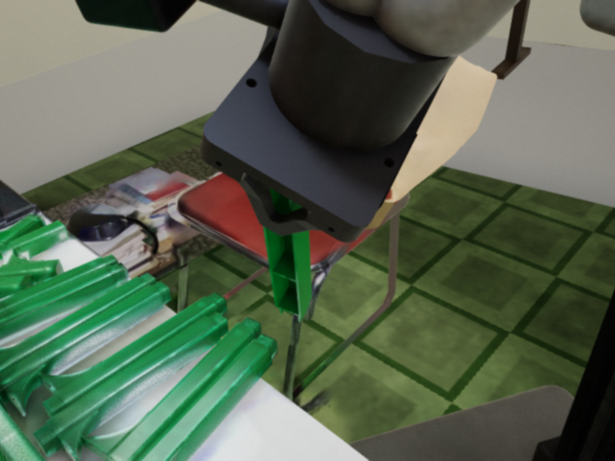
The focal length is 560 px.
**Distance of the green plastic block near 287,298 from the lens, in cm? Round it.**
38

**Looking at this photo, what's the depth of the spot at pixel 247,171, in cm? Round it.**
19

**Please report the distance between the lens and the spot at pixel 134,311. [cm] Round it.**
50

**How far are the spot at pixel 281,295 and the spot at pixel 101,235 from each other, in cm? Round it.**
99

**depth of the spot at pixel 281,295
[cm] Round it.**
37

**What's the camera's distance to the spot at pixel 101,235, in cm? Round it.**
125

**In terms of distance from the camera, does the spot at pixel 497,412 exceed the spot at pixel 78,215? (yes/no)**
No.

